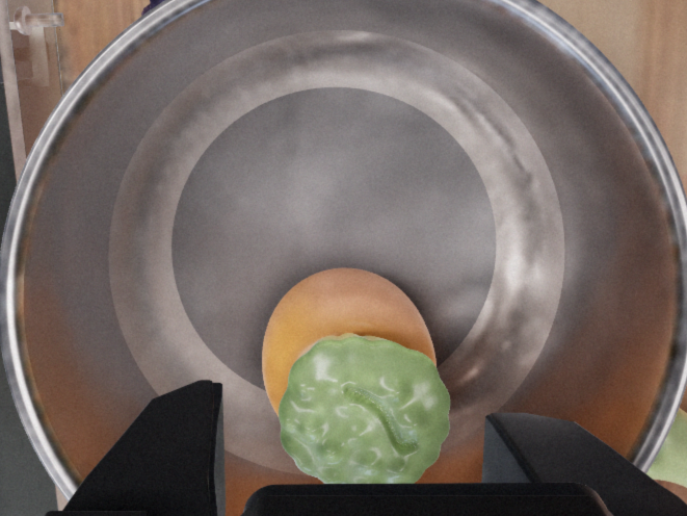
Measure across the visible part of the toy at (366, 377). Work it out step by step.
Physical size ≈ 3.5 cm
Opposite edges: (271, 405), (435, 357)
Size in the image = sqrt((435 - 271)^2 + (405 - 357)^2) = 171 px
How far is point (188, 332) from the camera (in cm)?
17.4
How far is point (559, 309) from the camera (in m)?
0.16
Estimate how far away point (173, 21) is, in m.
0.12
